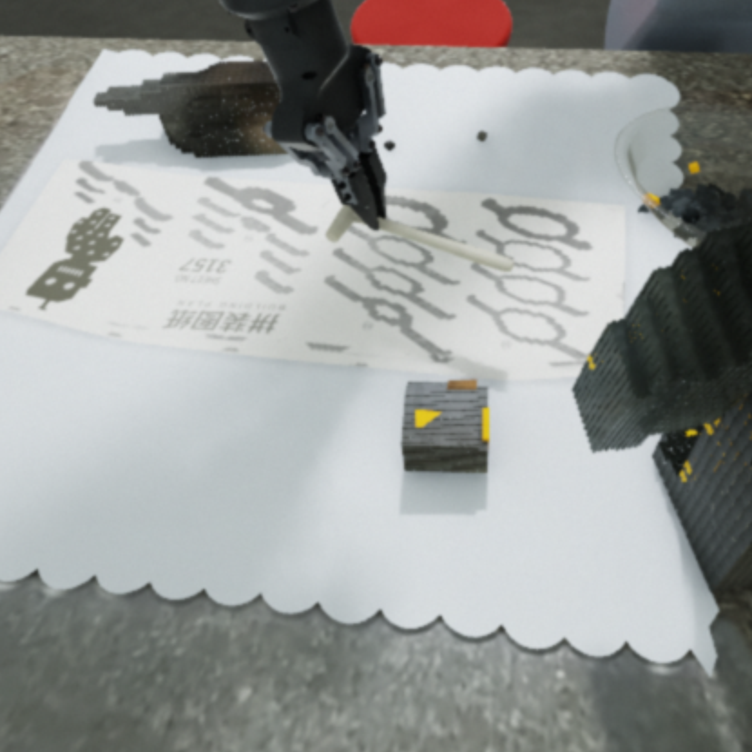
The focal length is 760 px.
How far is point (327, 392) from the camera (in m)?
0.552
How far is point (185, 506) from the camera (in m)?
0.501
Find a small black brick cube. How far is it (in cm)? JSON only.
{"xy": [472, 415], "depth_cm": 49.4}
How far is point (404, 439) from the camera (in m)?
0.485
